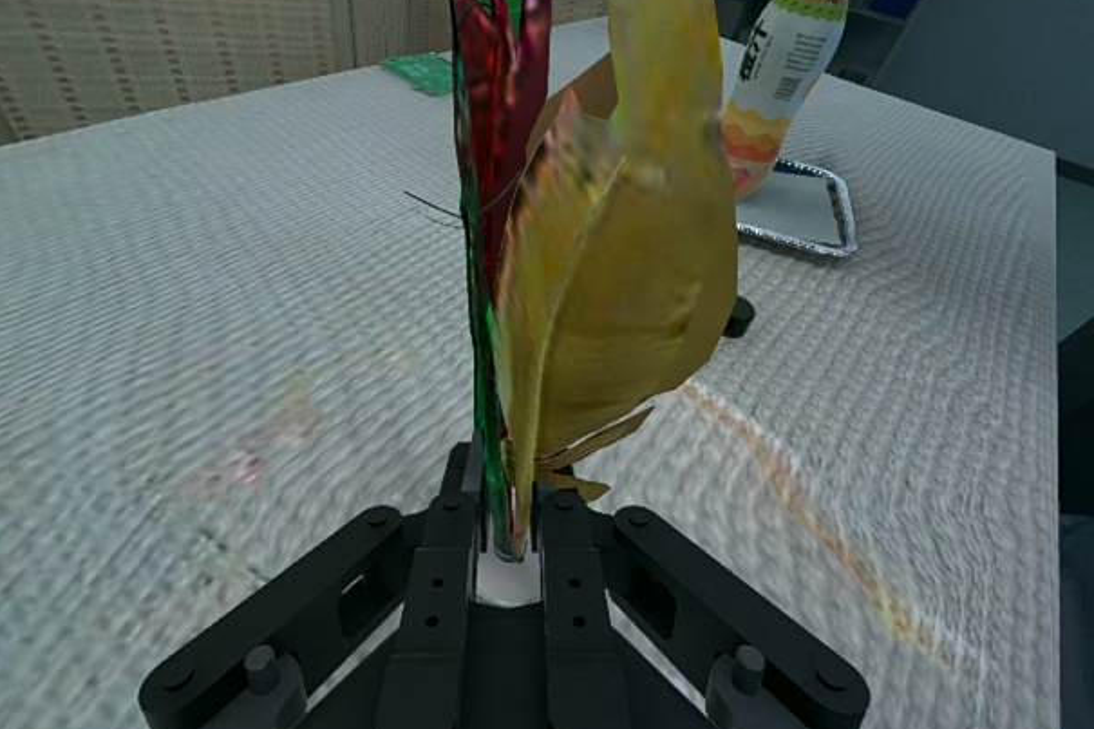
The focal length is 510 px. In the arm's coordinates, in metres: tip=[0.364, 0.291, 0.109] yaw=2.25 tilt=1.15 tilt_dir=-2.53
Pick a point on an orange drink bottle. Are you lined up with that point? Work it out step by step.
Orange drink bottle: pixel (782, 42)
Going straight down, the gripper lands at: (485, 561)
Gap right in the picture ≈ 0.214 m
Gap up in the picture ≈ 0.371 m
Picture right, in the arm's axes = (cos(yaw), sin(yaw)) = (cos(2.25), sin(2.25)) = (-0.628, 0.778)
Picture up, in the arm's axes = (-sin(yaw), cos(yaw)) = (-0.778, -0.628)
Move = gap right × picture right + gap up × picture up = 0.214 × (-0.628, 0.778) + 0.371 × (-0.778, -0.628) = (-0.423, -0.066) m
Goal = tip + move = (0.364, 0.291) + (-0.423, -0.066) = (-0.059, 0.225) m
Distance to move = √((-0.423)² + (-0.066)²) = 0.428 m
Lined up (within 0.02 m)? 0.428 ≥ 0.02, so no
